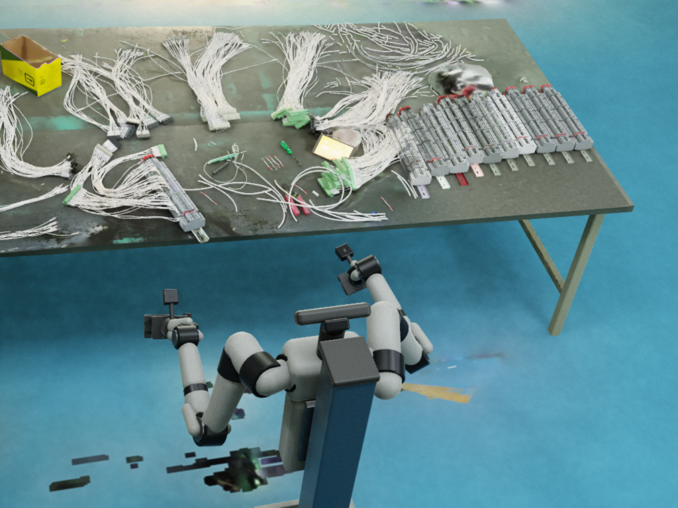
The terminal strip at 473,120 is at a depth of 13 ft.
The depth of the white wire harnesses at 350,175 is 12 ft.
The black plug harness at 167,121 sits 13 ft from the camera.
distance from the terminal strip at 473,120 to the black plug harness at 167,121 is roughly 4 ft
